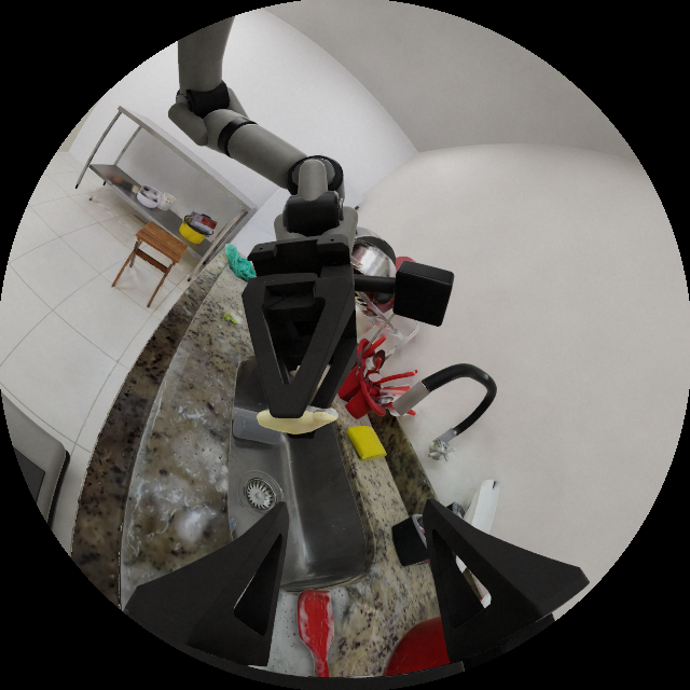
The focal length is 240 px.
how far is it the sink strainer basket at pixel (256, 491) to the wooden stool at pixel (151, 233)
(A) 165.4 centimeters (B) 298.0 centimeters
A
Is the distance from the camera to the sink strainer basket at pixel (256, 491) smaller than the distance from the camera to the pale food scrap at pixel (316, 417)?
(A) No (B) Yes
A
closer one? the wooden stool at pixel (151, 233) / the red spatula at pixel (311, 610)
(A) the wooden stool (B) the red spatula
B
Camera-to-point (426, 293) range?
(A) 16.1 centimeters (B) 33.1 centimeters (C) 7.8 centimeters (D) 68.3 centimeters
A
